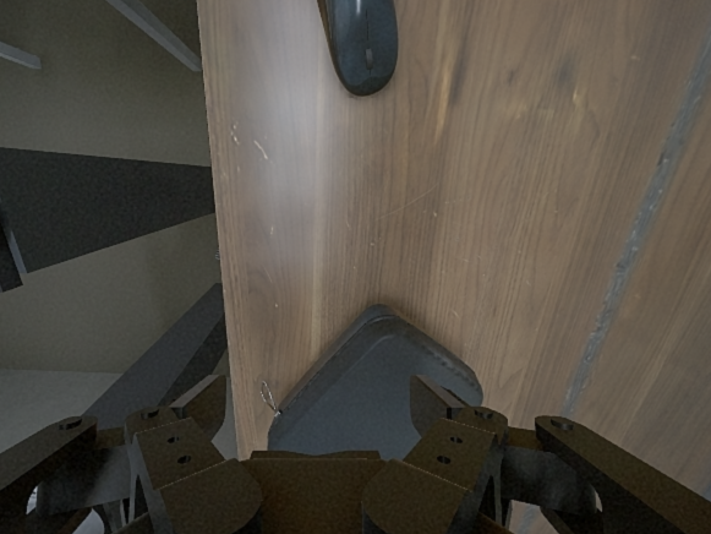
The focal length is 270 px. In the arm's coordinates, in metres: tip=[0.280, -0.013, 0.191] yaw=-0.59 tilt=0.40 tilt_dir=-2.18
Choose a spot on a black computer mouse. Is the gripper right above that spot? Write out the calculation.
Black computer mouse: pixel (349, 25)
Where the gripper would land: (321, 266)
Error right in the picture ≈ 0.022 m
Error up in the picture ≈ 0.212 m
Picture right, in the arm's axes = (cos(yaw), sin(yaw)) = (cos(-0.59), sin(-0.59)) = (0.831, -0.556)
Picture up, in the arm's axes = (-sin(yaw), cos(yaw)) = (0.556, 0.831)
Move = error right · picture right + error up · picture up = 0.022 · (0.831, -0.556) + 0.212 · (0.556, 0.831) = (0.136, 0.164) m
Goal = tip + move = (0.280, -0.013) + (0.136, 0.164) = (0.416, 0.151) m
Length of the move = √(0.136² + 0.164²) = 0.213 m
Lined up (within 0.02 m)? 0.213 ≥ 0.02, so no
